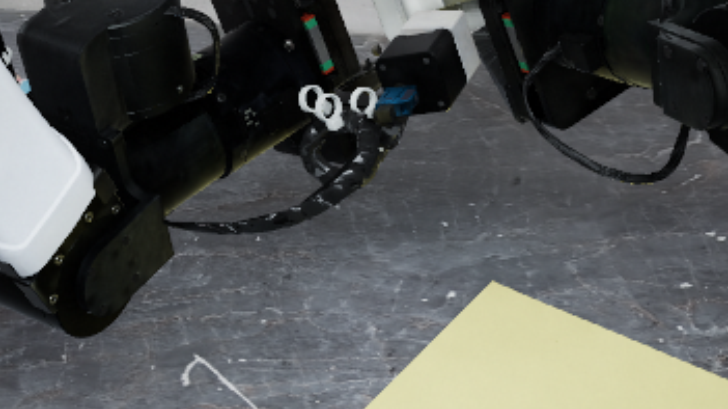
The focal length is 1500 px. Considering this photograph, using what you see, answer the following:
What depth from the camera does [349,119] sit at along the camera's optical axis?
679 millimetres

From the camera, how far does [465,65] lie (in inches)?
27.34

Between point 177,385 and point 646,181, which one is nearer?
point 646,181

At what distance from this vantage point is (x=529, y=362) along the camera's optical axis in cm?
84.3

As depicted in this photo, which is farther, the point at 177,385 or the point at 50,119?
the point at 177,385

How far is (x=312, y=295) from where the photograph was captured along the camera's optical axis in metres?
0.900

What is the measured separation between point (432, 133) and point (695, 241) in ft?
0.667

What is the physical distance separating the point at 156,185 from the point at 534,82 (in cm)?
18.3

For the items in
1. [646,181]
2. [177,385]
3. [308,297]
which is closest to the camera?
[646,181]

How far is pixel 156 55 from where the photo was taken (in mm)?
651

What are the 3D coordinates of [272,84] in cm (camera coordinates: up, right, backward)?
(5.8, -4.4, -71.7)

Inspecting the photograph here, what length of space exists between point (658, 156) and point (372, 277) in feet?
0.733

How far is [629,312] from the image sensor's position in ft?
2.872

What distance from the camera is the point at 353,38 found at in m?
1.142

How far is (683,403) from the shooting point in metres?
0.812

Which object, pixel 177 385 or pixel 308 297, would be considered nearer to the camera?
pixel 177 385

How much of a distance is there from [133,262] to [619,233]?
0.375 meters

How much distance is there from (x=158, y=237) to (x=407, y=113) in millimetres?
125

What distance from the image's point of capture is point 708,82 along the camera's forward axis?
539mm

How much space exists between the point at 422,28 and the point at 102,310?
19.3 centimetres

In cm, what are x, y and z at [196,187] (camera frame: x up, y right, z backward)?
(0.8, -8.0, -71.2)

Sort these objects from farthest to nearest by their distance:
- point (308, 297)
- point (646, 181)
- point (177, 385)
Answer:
point (308, 297) → point (177, 385) → point (646, 181)

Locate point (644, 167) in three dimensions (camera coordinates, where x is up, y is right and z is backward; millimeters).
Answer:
(25, 185, -991)
